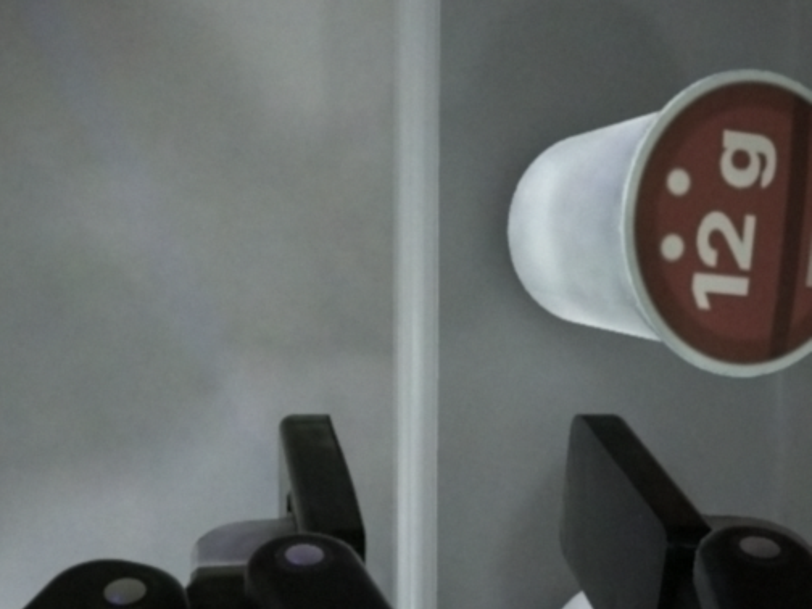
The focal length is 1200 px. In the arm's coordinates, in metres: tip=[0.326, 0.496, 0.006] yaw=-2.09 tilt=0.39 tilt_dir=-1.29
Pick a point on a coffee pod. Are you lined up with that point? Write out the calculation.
Coffee pod: at (638, 219)
Spot straight below the gripper: (319, 427)
Offset right in the picture ~ 0.032 m
Offset up in the picture ~ 0.037 m
Picture right, in the arm's axes = (cos(yaw), sin(yaw)) = (cos(-2.09), sin(-2.09)) = (-0.496, -0.868)
Picture up, in the arm's axes = (-sin(yaw), cos(yaw)) = (0.868, -0.496)
Move = offset right * picture right + offset up * picture up = 0.032 * (-0.496, -0.868) + 0.037 * (0.868, -0.496) = (0.016, -0.046) m
Target = tip + move = (0.326, 0.496) + (0.016, -0.046) = (0.342, 0.450) m
Length of the move = sqrt(0.016**2 + (-0.046)**2) = 0.049 m
Lined up (within 0.02 m)? 0.049 >= 0.02, so no
